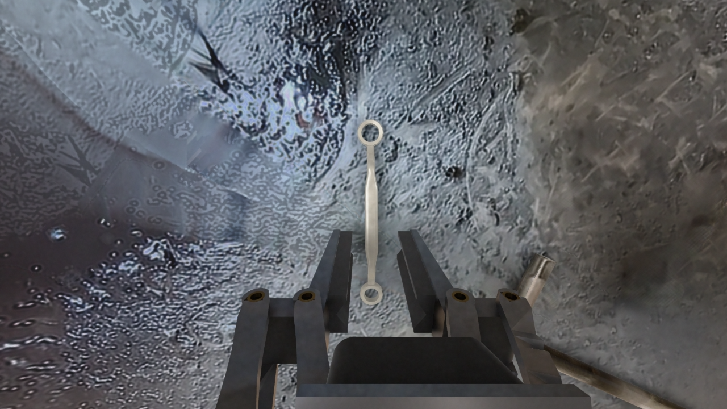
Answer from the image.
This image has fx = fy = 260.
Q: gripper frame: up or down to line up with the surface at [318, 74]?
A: up
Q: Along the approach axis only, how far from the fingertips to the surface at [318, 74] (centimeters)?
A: 4
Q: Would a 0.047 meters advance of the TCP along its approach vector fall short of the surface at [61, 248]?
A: No.
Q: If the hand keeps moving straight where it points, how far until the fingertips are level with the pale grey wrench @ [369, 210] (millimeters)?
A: 8
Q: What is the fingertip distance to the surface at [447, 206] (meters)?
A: 0.06
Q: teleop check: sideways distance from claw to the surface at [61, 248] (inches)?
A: left: 9
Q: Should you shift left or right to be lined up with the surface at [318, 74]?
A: left
